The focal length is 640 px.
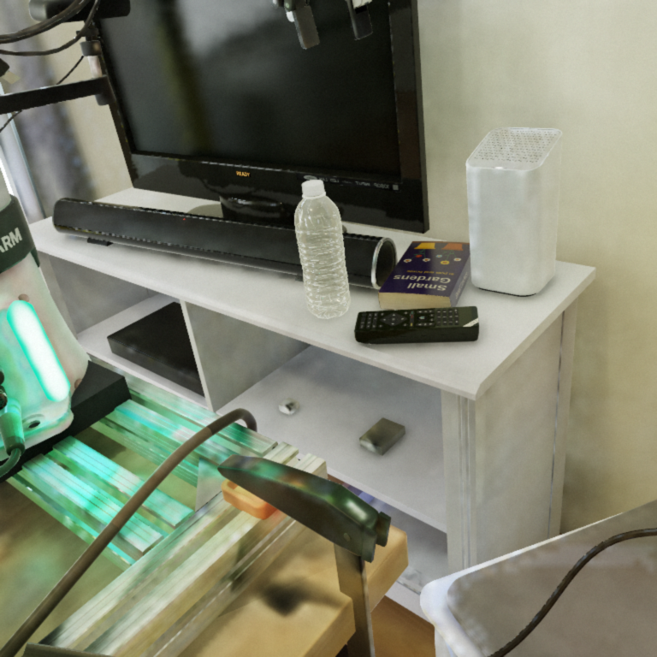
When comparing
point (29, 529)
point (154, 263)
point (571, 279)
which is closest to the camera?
point (29, 529)

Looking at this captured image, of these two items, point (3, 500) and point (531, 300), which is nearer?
point (3, 500)

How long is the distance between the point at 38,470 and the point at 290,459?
0.548 feet

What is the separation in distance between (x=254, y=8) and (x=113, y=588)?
3.207 feet

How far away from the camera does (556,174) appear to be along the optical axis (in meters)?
0.851

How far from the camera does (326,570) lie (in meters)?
0.372

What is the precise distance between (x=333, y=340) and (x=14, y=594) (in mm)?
541

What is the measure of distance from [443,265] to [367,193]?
0.208 meters

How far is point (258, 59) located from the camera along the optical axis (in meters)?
1.093

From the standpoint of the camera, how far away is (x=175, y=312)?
61.10 inches

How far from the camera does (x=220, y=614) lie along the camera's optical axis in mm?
352

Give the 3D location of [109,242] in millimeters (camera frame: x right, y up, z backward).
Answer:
(-448, 175, -1297)

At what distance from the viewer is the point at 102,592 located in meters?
0.327

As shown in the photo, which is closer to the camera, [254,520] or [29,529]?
[254,520]

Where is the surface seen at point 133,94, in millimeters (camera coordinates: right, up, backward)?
(-411, 495, -1344)

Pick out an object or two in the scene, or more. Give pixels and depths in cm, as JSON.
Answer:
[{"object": "white router", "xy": [519, 262], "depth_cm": 86.7}, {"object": "black remote", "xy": [461, 328], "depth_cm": 80.0}, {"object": "small box", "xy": [379, 443], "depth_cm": 108.3}, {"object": "black soundbar", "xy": [142, 222], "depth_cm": 119.9}, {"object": "clear plastic water bottle", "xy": [322, 250], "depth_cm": 84.9}]

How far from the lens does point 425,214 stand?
3.384ft

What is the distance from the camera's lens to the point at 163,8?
117.3 cm
